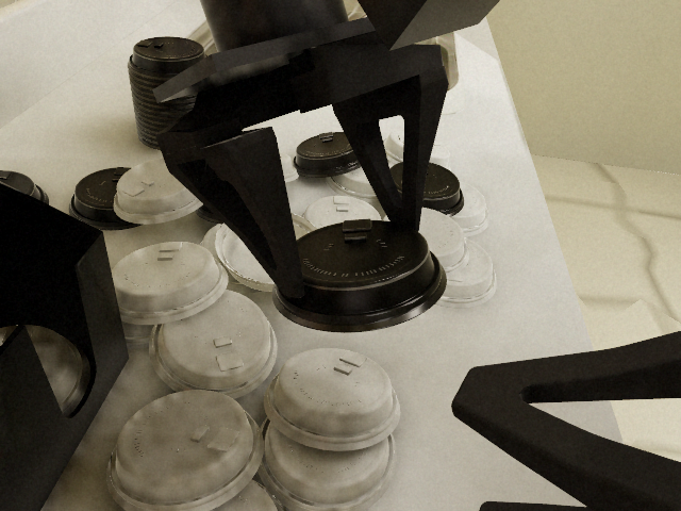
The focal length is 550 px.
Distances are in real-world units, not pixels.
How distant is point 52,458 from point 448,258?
296 millimetres

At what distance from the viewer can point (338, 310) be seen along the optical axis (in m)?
0.234

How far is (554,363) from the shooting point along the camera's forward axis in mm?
127

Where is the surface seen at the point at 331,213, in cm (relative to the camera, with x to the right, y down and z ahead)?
(-0.8, -3.8, 49.2)

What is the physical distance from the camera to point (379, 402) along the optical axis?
1.038 ft

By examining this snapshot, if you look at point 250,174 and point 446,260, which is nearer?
point 250,174

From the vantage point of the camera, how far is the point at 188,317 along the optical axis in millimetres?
360

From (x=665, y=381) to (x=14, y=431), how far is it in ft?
0.858

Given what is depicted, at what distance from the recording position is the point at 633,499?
0.092m

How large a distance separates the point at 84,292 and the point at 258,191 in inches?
5.86

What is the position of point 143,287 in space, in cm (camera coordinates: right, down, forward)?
(-12.8, 2.1, 35.6)

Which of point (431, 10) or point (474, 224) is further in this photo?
point (474, 224)

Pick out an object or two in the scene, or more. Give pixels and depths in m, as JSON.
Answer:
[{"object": "white lid", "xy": [229, 365], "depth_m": 0.342}, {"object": "black lid", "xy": [360, 257], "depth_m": 0.254}]

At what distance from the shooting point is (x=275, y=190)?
0.669 ft

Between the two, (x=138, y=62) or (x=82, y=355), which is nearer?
(x=82, y=355)

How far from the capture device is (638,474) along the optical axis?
9.4 centimetres

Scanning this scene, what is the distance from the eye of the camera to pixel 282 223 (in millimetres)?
213

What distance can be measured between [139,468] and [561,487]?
0.753ft
